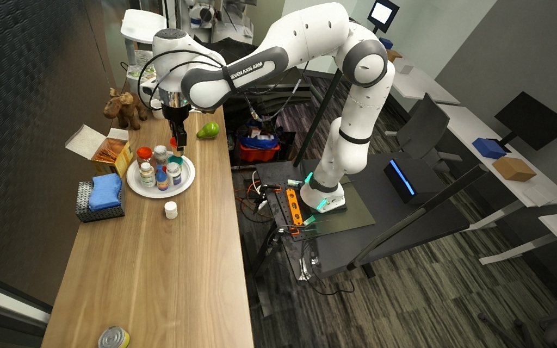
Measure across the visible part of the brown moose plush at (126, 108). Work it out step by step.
True size ≈ 14.9 cm
Opposite edges: (121, 127), (131, 91)
Size in pixels = √((131 − 121)² + (127 − 91)²) = 37 px
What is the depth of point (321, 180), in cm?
95.2
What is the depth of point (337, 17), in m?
0.517
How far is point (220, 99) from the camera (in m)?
0.552
